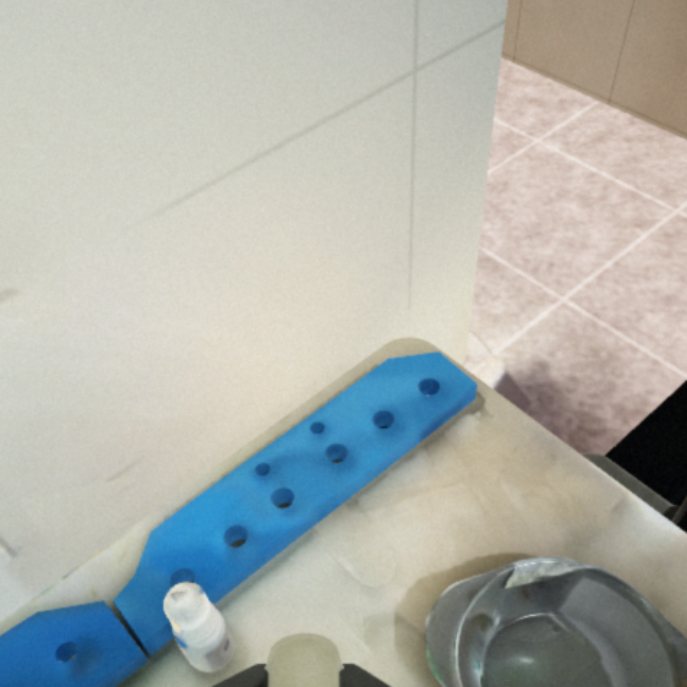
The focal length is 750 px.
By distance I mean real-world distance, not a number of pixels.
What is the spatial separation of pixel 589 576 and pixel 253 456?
170mm

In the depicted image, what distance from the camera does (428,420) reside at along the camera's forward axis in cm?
39.1

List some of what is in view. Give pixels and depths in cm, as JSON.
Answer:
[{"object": "blue rack", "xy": [227, 506], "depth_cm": 36.2}, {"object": "steel bowl", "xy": [561, 648], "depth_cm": 32.2}, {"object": "dropper bottle", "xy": [208, 648], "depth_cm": 30.2}]

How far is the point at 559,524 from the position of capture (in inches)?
14.32

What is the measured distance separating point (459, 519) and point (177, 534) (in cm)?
13.9

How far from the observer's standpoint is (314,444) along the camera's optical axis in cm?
38.4

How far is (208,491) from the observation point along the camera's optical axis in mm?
369

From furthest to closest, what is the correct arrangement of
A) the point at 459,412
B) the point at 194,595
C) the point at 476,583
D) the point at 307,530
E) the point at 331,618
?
the point at 459,412 → the point at 307,530 → the point at 331,618 → the point at 476,583 → the point at 194,595

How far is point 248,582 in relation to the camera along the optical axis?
35.1cm

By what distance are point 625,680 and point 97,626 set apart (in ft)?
0.760

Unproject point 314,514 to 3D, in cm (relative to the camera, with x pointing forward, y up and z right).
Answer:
(36.1, -8.4, -1.4)

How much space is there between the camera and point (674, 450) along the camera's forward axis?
4.325ft

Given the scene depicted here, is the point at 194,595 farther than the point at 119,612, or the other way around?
the point at 119,612

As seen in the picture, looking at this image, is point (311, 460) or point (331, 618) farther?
point (311, 460)

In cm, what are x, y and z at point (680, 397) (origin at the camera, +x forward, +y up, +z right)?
(139.5, -10.3, 62.2)

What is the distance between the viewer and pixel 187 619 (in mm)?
282

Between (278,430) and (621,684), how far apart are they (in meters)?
0.208

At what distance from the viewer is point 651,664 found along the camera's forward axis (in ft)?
0.993
